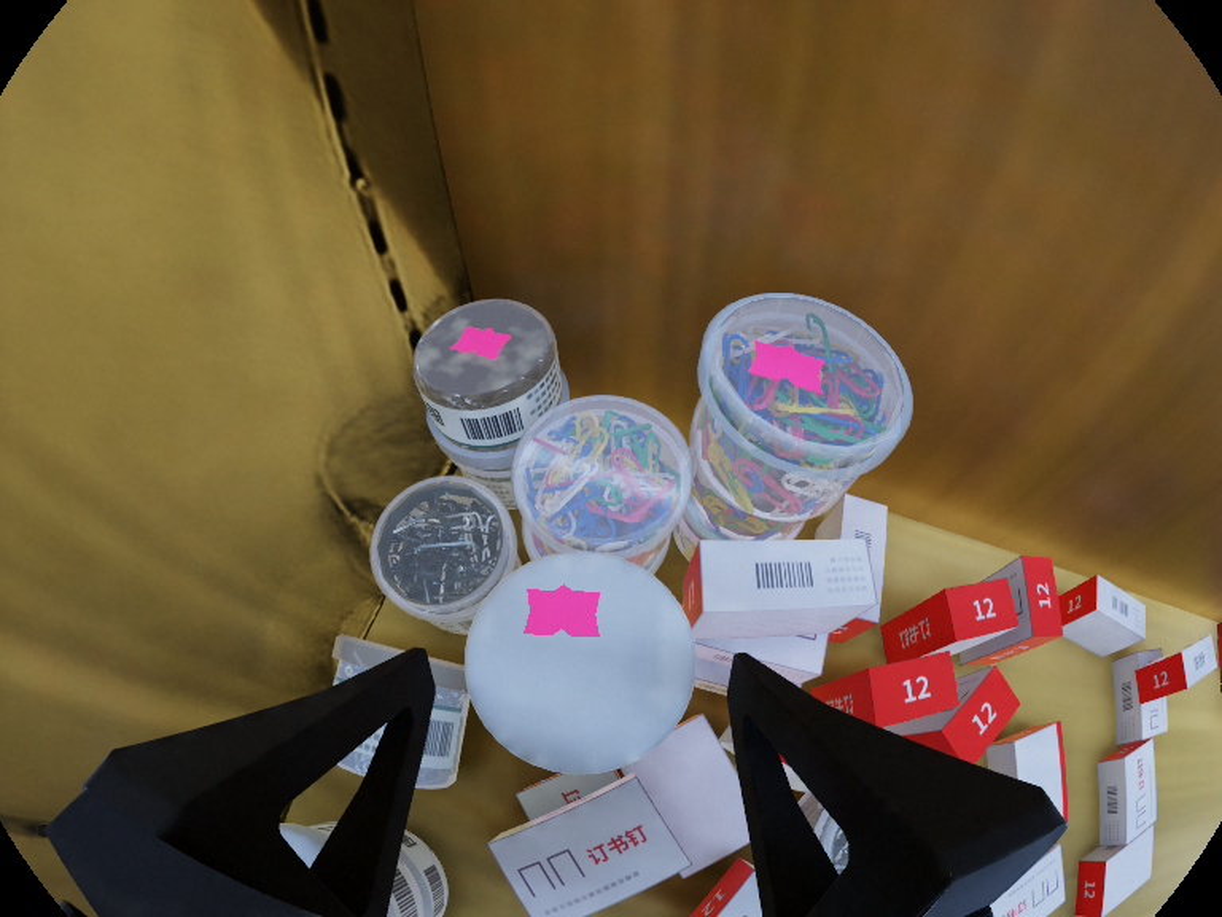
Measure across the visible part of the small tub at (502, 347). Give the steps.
Physical span ≈ 5.0 cm
Opposite edges: (426, 407), (556, 341)
Span in the image = √((556 - 426)² + (407 - 341)²) = 146 px
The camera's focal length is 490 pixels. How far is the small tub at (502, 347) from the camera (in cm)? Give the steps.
Depth = focal length × physical span / span in the image = 490 × 5.0 / 146 = 16.8 cm
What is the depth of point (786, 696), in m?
0.07
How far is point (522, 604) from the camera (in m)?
0.12
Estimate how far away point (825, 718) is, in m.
0.06
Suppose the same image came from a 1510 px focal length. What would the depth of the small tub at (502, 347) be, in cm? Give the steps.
Depth = focal length × physical span / span in the image = 1510 × 5.0 / 146 = 51.7 cm
